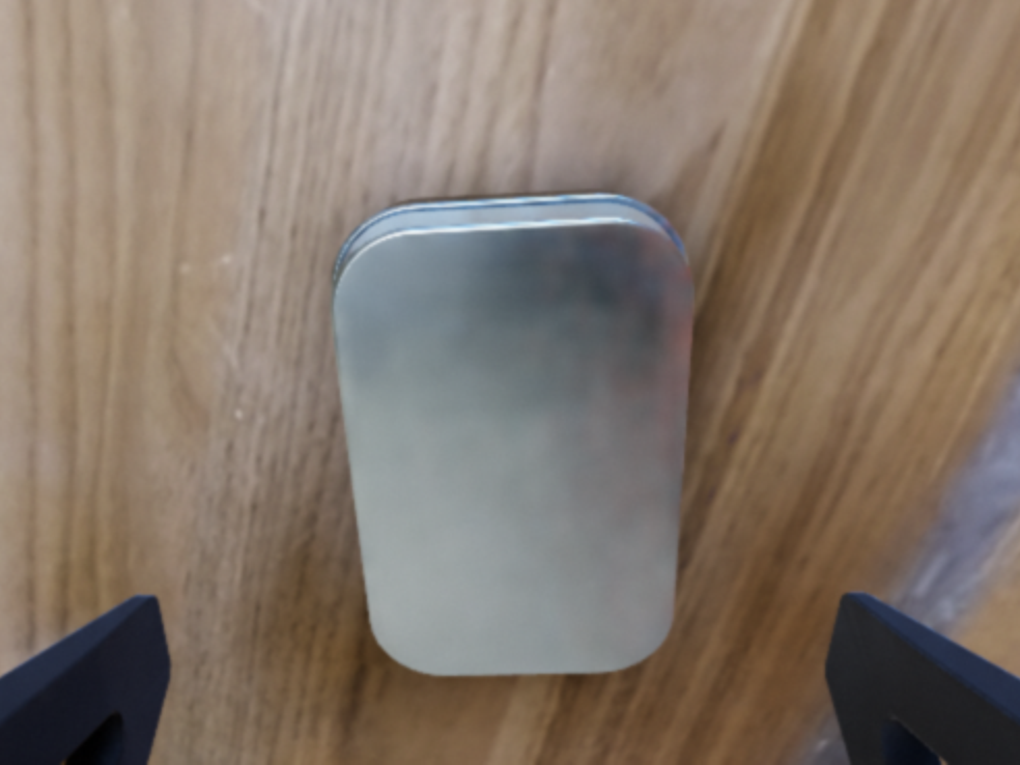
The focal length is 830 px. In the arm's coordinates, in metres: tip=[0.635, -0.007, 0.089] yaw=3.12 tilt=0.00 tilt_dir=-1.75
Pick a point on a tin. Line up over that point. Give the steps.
Tin: at (513, 525)
Spot straight below the gripper: (487, 463)
Error right in the image: about 0.004 m
Error up in the image: about -0.013 m
Image right, in the arm's axes = (cos(yaw), sin(yaw)) = (cos(3.12), sin(3.12)) = (-1.000, 0.022)
Image up, in the arm's axes = (-sin(yaw), cos(yaw)) = (-0.022, -1.000)
Move = error right * image right + error up * image up = 0.004 * (-1.000, 0.022) + (-0.013) * (-0.022, -1.000) = (-0.004, 0.013) m
Target = tip + move = (0.635, -0.007) + (-0.004, 0.013) = (0.631, 0.006) m
Length of the move = sqrt((-0.004)^2 + 0.013^2) = 0.014 m
Lined up to begin with (within 0.02 m)? 0.014 < 0.02, so yes
